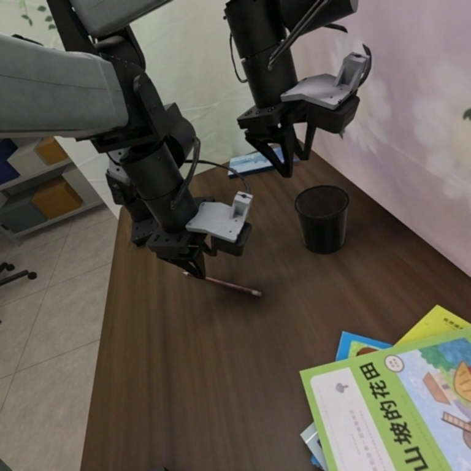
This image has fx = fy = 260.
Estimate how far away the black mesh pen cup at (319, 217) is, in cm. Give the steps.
Actual size ≈ 12.5 cm
Endpoints: (316, 253), (323, 184)
Apparent size = sqrt((323 - 316)^2 + (253 - 184)^2) = 69 px
Distance from the camera = focal length * actual size / apparent size = 260 * 12.5 / 69 = 47.1 cm
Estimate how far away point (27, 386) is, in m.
1.336
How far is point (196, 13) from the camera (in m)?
0.590
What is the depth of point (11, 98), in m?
0.148
